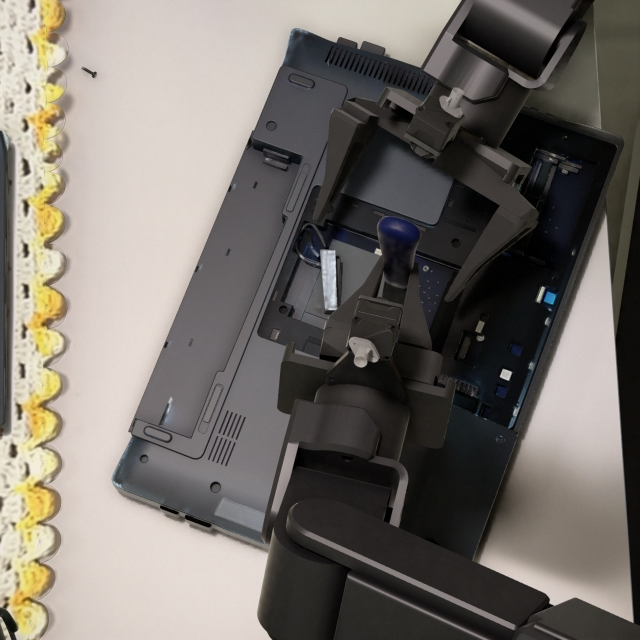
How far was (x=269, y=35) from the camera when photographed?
1.773 meters

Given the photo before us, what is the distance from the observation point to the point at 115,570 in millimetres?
1673

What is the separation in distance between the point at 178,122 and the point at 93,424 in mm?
223

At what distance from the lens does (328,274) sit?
66.48 inches

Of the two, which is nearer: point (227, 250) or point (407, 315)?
point (407, 315)

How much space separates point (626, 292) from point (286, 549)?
3.134ft

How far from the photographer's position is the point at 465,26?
1618 millimetres

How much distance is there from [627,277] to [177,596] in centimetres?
73.4

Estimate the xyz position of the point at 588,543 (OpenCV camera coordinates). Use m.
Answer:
(0.178, 0.149, 1.671)

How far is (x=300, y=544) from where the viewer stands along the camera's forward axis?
1362mm

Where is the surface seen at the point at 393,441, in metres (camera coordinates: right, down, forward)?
(0.042, 0.070, 1.453)

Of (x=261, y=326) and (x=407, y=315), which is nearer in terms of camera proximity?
(x=407, y=315)

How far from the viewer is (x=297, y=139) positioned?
1.716m

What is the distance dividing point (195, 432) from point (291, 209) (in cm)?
16.8

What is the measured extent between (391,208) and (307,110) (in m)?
0.091

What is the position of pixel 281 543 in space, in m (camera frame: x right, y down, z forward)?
(-0.021, 0.121, 1.364)

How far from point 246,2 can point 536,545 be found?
43.7 centimetres

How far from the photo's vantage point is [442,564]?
4.436ft

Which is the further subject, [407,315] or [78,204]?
[78,204]

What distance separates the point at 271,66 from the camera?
176.6 centimetres

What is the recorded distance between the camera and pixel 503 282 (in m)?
1.691
